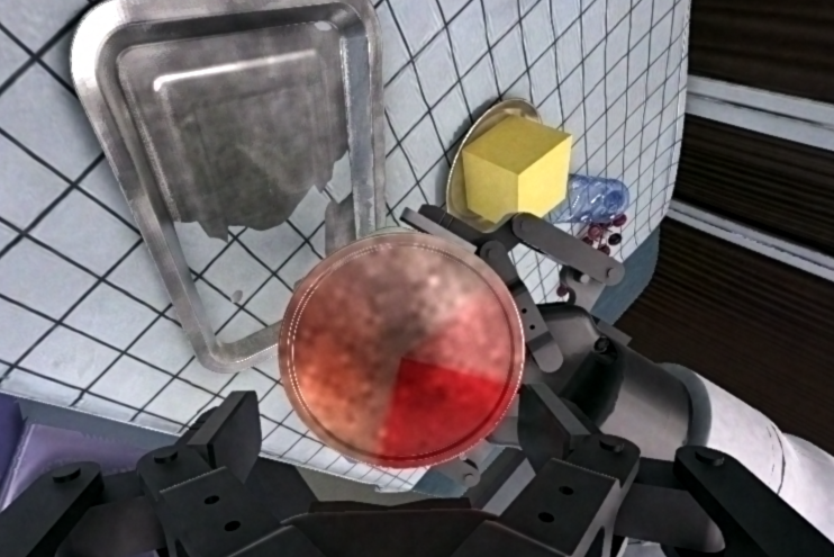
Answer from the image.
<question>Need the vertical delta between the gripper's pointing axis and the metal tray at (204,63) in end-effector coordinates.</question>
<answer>Aligning the fingers with the metal tray, as seen in the wrist camera, takes a vertical move of 14.5 centimetres up.</answer>
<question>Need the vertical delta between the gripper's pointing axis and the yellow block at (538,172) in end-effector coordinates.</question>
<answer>Aligning the fingers with the yellow block, as seen in the wrist camera, takes a vertical move of 9.6 centimetres up.</answer>
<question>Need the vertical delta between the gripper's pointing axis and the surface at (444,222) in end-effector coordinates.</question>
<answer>Aligning the fingers with the surface at (444,222), as seen in the wrist camera, takes a vertical move of 5.9 centimetres up.</answer>
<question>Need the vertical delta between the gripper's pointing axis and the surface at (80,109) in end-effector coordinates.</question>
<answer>Aligning the fingers with the surface at (80,109), as seen in the wrist camera, takes a vertical move of 11.4 centimetres up.</answer>
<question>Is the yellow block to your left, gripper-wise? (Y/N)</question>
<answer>N</answer>
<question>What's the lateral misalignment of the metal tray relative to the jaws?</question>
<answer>Laterally, the metal tray lies away from the gripper tips by 10.5 centimetres to the left.</answer>
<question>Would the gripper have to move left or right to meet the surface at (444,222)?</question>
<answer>To grasp the surface at (444,222), the jaws have to slide right.</answer>
